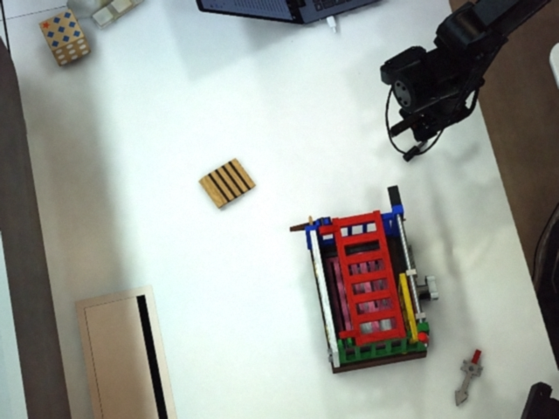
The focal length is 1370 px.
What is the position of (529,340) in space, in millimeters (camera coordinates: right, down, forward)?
(364, 191, 1988)

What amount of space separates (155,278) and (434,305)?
420 mm

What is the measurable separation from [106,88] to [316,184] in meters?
0.376

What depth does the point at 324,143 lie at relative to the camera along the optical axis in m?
2.120

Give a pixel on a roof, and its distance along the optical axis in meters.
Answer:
(378, 315), 1.890 meters

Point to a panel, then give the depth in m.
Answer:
[402, 287], 1.910 m

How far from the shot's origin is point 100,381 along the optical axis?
2.003m

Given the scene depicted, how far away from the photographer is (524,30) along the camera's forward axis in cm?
300.7

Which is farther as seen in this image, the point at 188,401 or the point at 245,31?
the point at 245,31

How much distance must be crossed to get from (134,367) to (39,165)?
0.365m

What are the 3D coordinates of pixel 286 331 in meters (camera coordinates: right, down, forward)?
(0.010, 0.180, 2.015)

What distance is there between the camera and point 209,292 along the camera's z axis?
204.4cm

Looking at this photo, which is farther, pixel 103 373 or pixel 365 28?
pixel 365 28

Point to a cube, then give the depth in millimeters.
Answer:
(65, 46), 2150 millimeters

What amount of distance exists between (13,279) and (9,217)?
0.346 feet

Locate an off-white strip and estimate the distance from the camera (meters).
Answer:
(102,19), 2.206 meters

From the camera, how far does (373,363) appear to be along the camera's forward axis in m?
1.969

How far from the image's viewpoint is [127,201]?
6.907 feet

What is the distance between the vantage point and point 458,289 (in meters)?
2.022

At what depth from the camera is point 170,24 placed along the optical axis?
2211 millimetres
